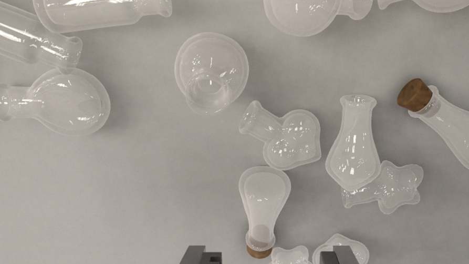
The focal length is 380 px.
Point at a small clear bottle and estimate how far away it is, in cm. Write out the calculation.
Position in the image: (284, 134)
Endpoints: (239, 129), (320, 145)
Span in pixels = √((320 − 239)² + (145 − 129)²) = 83 px
Real span ≈ 2.4 cm
Distance = focal length × real span / span in pixels = 380 × 2.4 / 83 = 11.0 cm
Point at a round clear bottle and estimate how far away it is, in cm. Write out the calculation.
Position in the image: (81, 96)
Endpoints: (55, 68), (55, 131)
Span in pixels = 131 − 68 = 63 px
Real span ≈ 1.7 cm
Distance = focal length × real span / span in pixels = 380 × 1.7 / 63 = 10.3 cm
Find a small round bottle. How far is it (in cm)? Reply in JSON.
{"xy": [207, 77], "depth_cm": 8.0}
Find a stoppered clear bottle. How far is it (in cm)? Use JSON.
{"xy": [254, 186], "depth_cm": 11.3}
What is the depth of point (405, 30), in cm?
10.3
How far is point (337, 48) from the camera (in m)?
0.104
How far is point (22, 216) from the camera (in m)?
0.127
